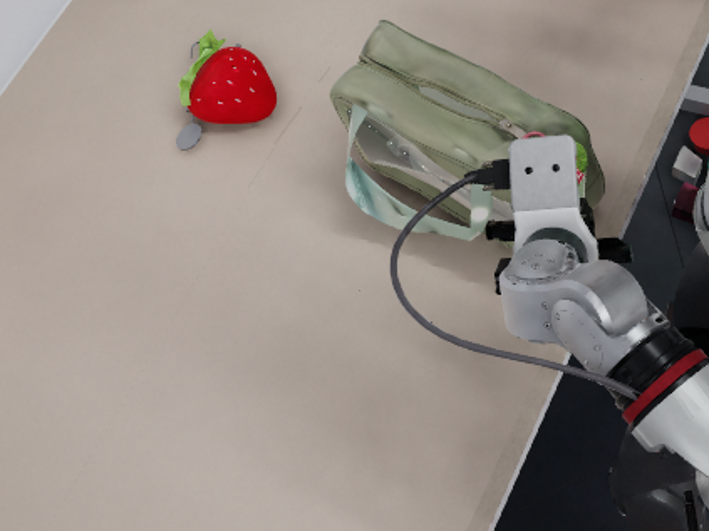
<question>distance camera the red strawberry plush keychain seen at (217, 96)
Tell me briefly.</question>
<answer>It's about 44.4 inches away.</answer>
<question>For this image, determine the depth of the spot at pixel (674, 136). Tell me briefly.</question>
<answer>Maybe 74.2 inches.</answer>
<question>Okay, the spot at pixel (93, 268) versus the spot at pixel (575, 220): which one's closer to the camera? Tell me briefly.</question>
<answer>the spot at pixel (575, 220)</answer>
